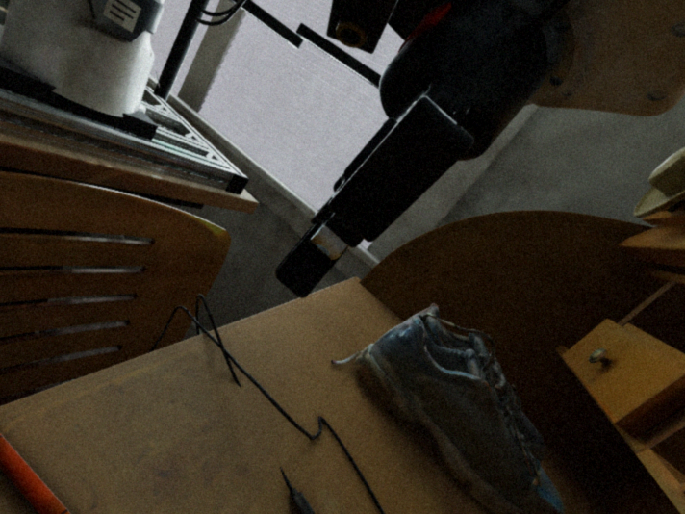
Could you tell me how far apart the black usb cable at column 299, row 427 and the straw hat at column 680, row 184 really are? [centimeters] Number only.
54.1
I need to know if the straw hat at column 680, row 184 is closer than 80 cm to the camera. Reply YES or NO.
YES
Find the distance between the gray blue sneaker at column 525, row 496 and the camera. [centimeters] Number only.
38.2
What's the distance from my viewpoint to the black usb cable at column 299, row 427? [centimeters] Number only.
26.2
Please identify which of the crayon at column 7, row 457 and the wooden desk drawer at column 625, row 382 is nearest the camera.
crayon
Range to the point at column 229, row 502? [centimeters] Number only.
20.5
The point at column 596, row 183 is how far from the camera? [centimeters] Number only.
73.3
